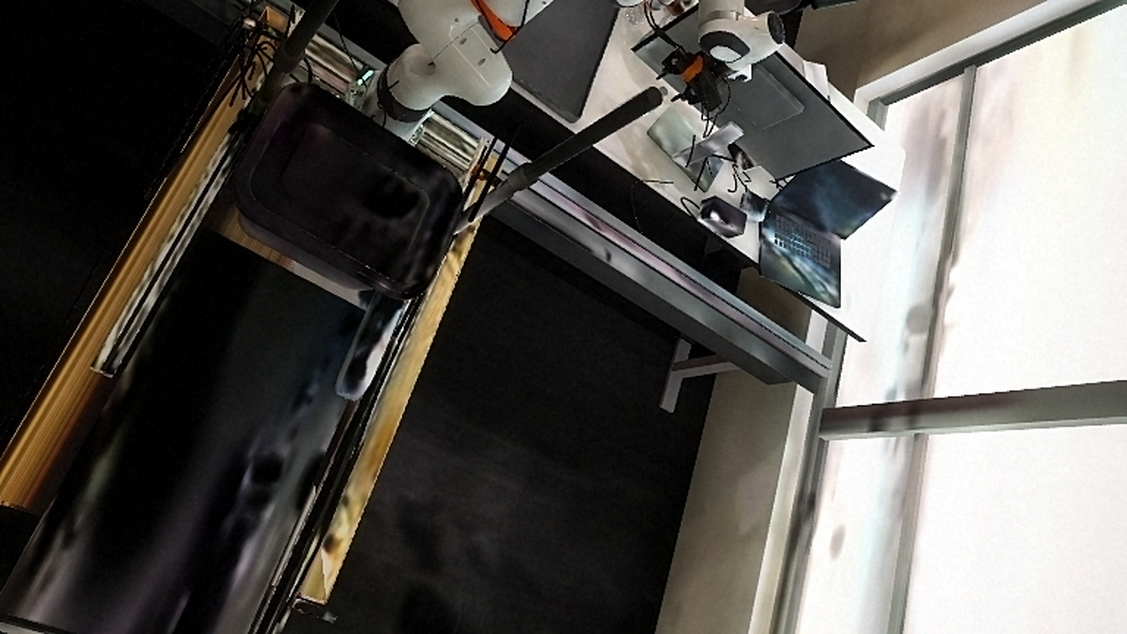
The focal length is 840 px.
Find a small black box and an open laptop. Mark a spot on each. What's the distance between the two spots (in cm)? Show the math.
Small black box: pixel (727, 216), depth ≈ 230.1 cm
Open laptop: pixel (788, 248), depth ≈ 249.3 cm
Gap across the image ≈ 23.2 cm
Depth gap = 249.3 - 230.1 = 19.2 cm
Total distance = √(gap across the image² + depth gap²) = √(23.2² + 19.2²) = 30.1 cm
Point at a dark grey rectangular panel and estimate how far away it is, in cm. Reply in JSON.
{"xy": [813, 134], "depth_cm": 214.1}
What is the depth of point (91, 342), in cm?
146.6
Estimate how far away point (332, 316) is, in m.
1.694
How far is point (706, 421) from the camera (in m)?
3.205
